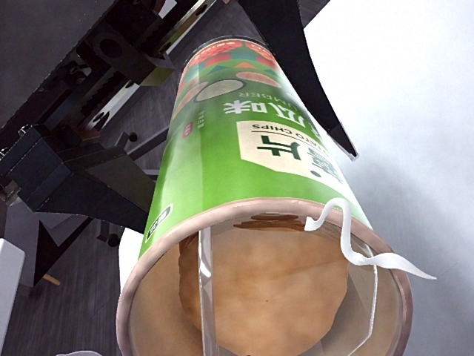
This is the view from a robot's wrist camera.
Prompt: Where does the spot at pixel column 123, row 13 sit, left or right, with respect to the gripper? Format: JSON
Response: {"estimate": "left"}

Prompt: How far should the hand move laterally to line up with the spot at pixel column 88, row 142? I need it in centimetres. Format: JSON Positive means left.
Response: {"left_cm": 5.2}

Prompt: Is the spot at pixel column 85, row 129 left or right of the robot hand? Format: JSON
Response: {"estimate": "left"}

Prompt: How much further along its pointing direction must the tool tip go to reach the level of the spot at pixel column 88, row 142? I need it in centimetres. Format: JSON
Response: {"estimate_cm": 11.6}

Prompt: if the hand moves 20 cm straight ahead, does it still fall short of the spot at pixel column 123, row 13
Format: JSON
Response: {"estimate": false}

